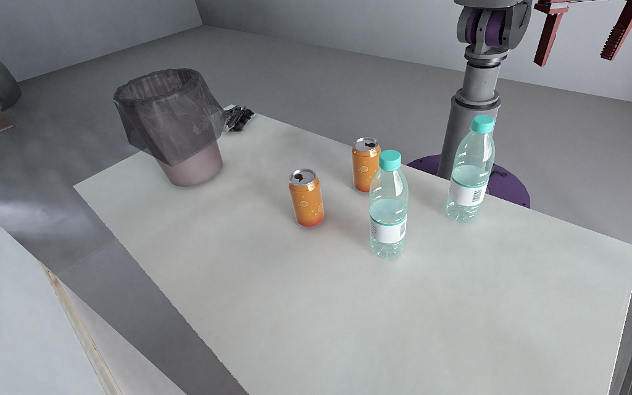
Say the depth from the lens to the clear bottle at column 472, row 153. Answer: The depth is 54.8 centimetres.
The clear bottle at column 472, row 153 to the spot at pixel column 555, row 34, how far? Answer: Estimated: 19.7 centimetres.
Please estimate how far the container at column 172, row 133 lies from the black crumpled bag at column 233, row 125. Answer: They're about 33.8 centimetres apart.
